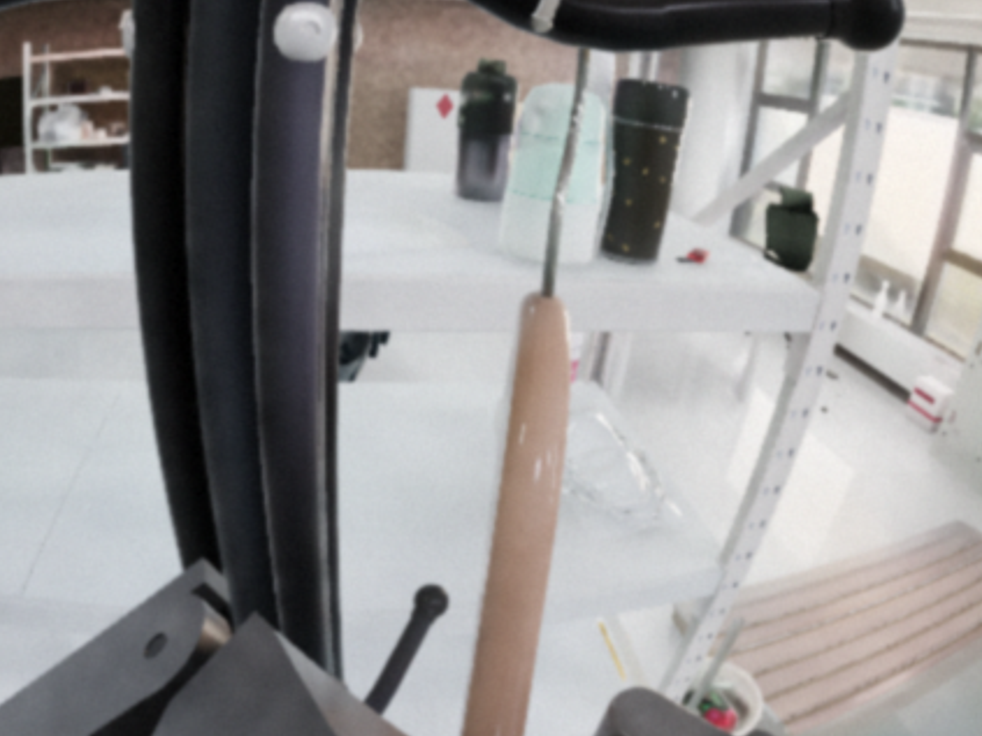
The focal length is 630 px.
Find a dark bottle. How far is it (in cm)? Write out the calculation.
Position in the image: (481, 161)
Endpoints: (479, 201), (492, 60)
Apparent size = √((492 - 479)² + (201 - 60)²) = 142 px
Physical size ≈ 20.3 cm
Depth = focal length × physical size / apparent size = 630 × 20.3 / 142 = 90.1 cm
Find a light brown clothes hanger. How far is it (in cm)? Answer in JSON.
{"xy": [509, 690], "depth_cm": 10.3}
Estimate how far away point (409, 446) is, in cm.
105.4
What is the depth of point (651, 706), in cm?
9.7
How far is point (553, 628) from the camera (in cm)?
118.5
